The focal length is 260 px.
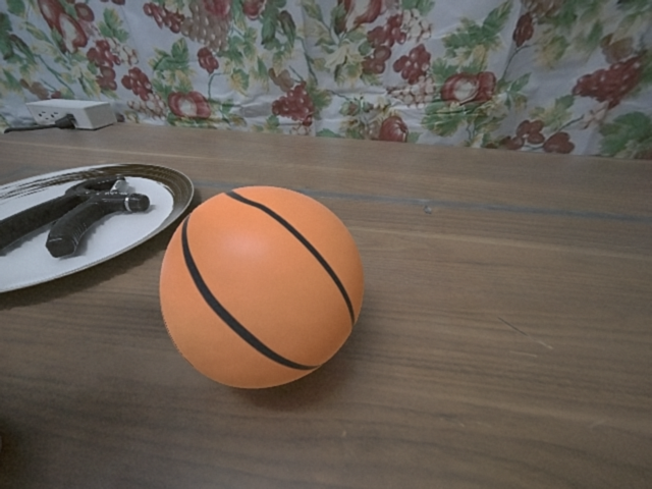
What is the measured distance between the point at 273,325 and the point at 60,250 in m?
0.264

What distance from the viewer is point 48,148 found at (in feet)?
1.568

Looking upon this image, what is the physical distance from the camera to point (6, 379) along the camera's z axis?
0.164 m

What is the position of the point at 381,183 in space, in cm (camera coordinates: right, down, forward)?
(8.7, -9.4, 40.1)

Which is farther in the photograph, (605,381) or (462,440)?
(605,381)

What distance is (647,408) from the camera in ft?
0.530

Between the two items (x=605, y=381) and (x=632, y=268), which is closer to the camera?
(x=605, y=381)

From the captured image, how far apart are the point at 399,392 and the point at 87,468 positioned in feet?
0.570

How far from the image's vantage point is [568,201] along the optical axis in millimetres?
374

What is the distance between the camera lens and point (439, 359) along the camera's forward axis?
182mm

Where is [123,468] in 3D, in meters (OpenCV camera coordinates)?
(-0.104, 0.115, 0.132)

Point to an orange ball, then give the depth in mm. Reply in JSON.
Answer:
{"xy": [250, 287], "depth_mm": 100}

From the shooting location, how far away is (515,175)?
0.441m

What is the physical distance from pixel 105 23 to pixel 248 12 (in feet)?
0.980

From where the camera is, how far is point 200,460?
0.135 meters

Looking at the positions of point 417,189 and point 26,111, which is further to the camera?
point 26,111

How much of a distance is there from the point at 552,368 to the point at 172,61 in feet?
2.493

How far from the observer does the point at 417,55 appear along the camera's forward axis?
0.481 metres

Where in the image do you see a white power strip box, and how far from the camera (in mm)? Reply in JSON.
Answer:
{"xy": [42, 115], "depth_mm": 559}
